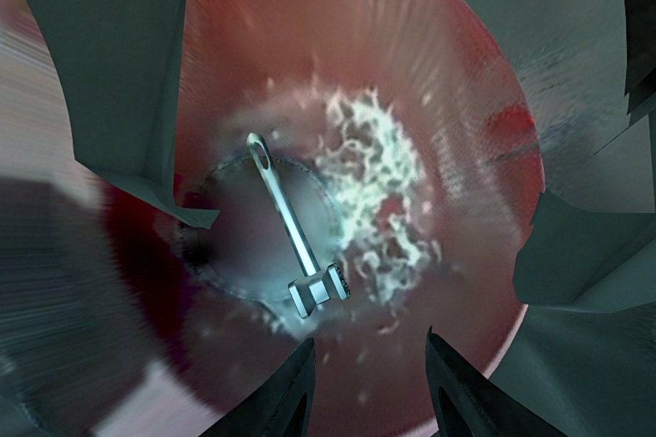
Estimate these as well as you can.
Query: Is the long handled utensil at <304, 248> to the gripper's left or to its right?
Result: Should be left.
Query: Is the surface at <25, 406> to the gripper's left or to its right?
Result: Should be left.
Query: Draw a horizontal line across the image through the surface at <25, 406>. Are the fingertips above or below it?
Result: In the image, the fingertips are above the surface at <25, 406>.
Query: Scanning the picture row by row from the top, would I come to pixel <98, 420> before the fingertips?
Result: No.
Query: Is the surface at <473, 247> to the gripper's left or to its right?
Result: Should be right.
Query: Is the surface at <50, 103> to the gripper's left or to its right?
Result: Should be left.
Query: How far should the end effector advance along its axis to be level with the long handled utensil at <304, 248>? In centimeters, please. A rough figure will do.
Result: About 19 cm.
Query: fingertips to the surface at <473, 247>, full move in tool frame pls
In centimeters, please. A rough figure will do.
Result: Measured from the fingertips in the end effector's frame, the surface at <473, 247> lies 11 cm to the right, 3 cm down and 17 cm forward.
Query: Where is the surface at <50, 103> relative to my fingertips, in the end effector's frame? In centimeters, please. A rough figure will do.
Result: In the gripper's frame, the offset from the fingertips to the surface at <50, 103> is 25 cm to the left, 10 cm up and 14 cm forward.
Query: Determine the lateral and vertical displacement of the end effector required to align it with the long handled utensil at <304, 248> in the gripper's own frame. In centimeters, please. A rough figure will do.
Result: The gripper should go 8 cm to the left and 4 cm down.
